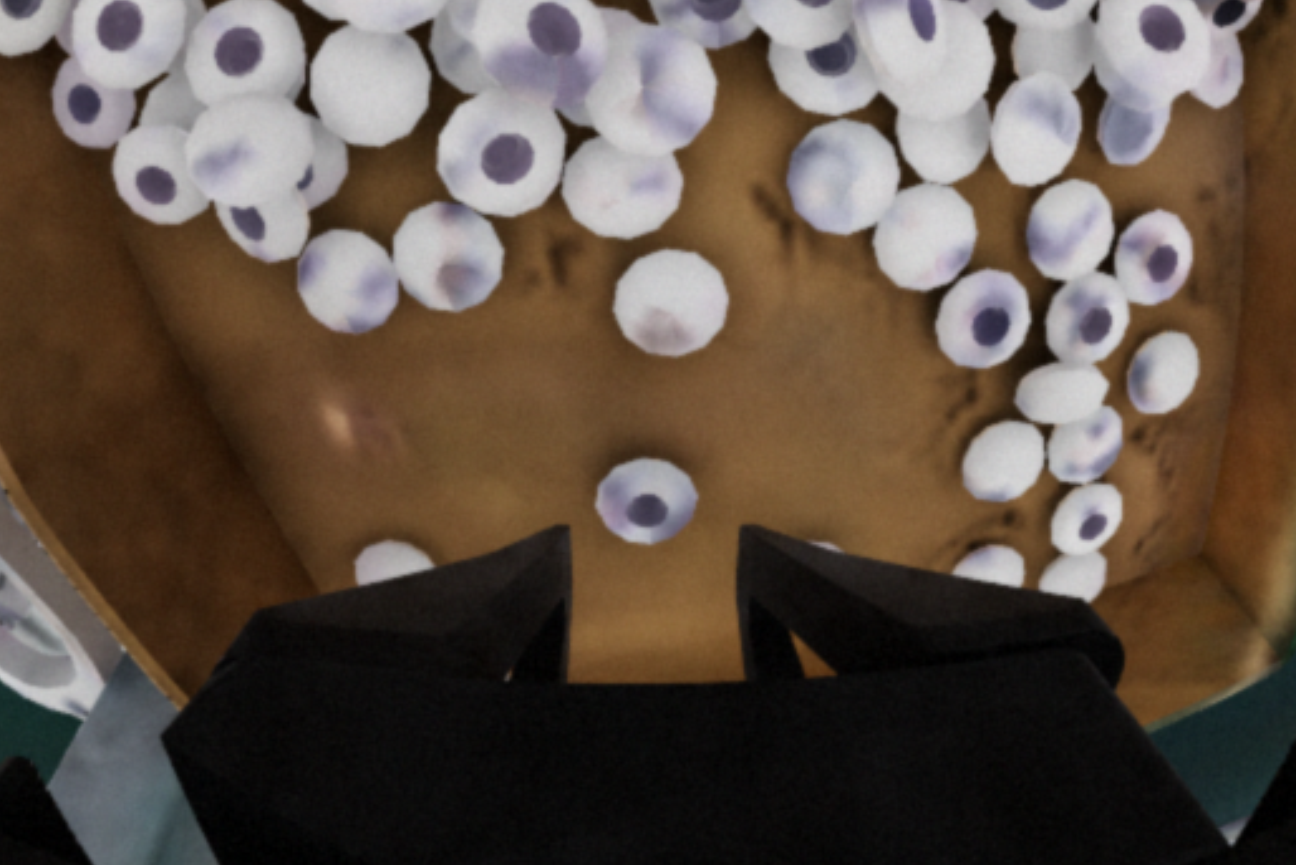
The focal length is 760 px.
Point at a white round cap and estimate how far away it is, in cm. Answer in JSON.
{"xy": [644, 510], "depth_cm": 14.5}
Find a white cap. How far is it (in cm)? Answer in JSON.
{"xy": [936, 218], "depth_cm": 11.7}
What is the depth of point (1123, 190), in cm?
12.2
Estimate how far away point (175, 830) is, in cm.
10.4
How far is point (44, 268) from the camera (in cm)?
9.9
